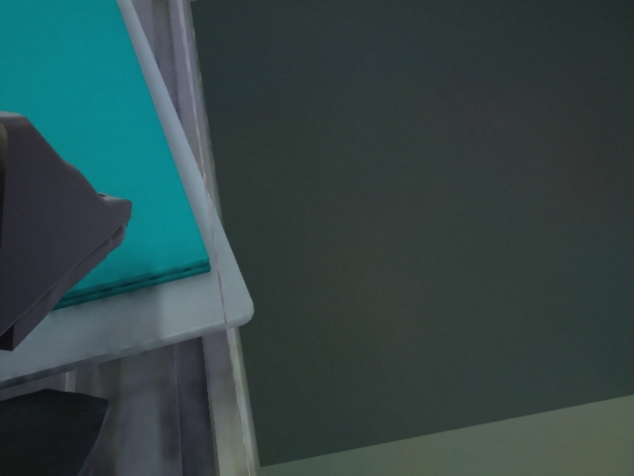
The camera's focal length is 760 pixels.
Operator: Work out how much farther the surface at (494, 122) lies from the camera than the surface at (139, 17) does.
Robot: My estimate is 1.28 m.
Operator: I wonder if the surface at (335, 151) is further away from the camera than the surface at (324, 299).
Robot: Yes
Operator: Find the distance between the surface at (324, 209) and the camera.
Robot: 1.46 m, roughly.
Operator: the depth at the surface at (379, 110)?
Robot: I'd estimate 1.75 m.
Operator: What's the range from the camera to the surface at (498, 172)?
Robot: Somewhere near 1.54 m.
